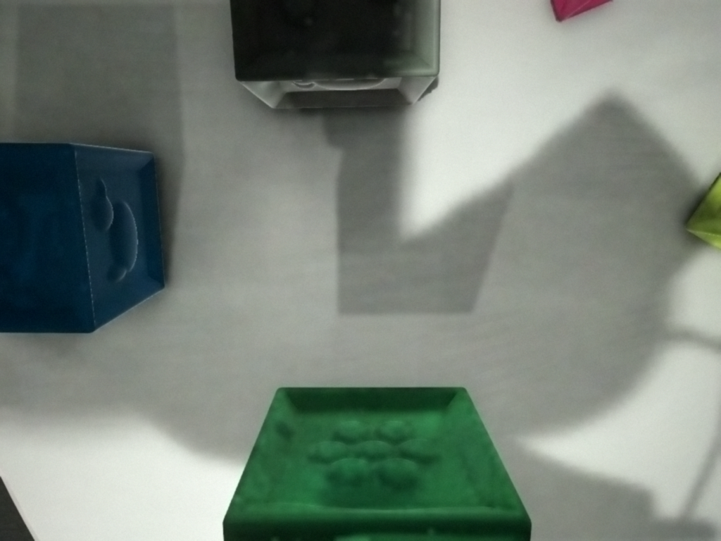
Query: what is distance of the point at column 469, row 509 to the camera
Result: 8.4 cm
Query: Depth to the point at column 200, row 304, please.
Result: 19.0 cm
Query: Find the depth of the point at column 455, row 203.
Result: 18.2 cm
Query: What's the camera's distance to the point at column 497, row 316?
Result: 19.2 cm
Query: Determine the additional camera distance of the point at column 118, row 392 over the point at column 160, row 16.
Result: 3.0 cm
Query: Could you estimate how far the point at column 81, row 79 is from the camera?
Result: 17.2 cm
